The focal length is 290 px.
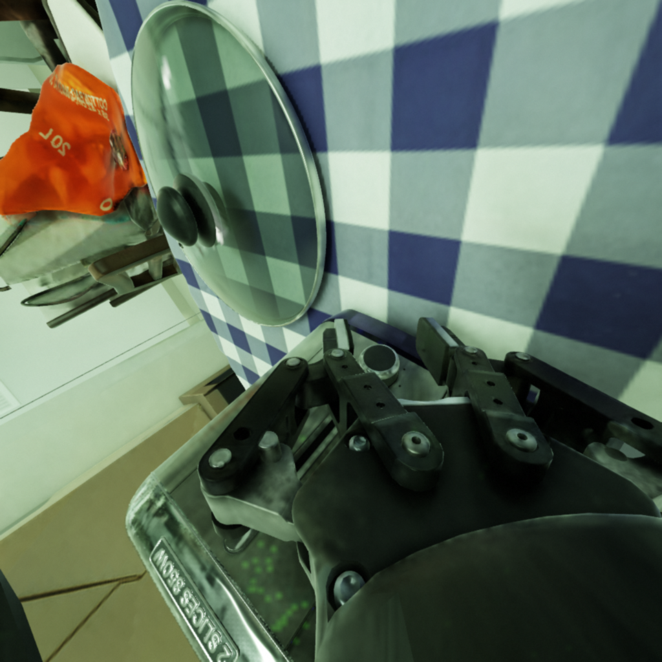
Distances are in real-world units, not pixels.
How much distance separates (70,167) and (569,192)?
1.021 metres

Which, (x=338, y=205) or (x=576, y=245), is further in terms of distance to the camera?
(x=338, y=205)

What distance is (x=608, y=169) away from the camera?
0.106 m

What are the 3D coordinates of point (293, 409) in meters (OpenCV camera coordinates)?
(-0.014, 0.029, 0.105)

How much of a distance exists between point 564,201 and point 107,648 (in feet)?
3.102

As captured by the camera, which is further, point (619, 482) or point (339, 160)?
point (339, 160)

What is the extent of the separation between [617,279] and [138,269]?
1.094 meters

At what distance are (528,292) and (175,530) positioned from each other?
0.198 metres

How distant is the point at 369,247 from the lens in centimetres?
19.1

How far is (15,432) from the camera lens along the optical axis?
79.1 centimetres

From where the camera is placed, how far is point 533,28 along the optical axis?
10.1 centimetres

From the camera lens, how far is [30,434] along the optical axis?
744 millimetres

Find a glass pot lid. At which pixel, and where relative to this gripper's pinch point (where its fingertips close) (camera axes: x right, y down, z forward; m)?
[183,67], offset (-0.125, -0.171, 0.018)

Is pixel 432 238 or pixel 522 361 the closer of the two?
pixel 522 361

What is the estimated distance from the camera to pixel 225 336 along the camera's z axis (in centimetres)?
44.2

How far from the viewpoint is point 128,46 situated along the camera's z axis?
9.68 inches

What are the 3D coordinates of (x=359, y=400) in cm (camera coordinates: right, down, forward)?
(0.9, 2.1, 8.7)

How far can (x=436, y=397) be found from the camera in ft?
0.540
